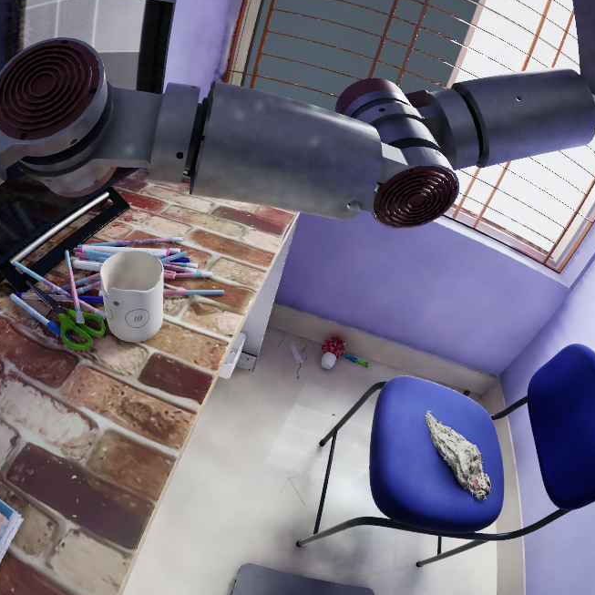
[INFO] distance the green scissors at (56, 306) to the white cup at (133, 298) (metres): 0.148
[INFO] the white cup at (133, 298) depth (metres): 0.354
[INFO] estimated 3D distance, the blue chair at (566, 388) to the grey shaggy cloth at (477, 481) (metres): 0.311
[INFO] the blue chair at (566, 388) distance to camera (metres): 0.652
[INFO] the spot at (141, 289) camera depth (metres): 0.436
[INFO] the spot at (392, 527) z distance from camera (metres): 0.612
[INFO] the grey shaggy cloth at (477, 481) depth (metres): 0.660
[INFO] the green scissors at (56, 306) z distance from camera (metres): 0.390
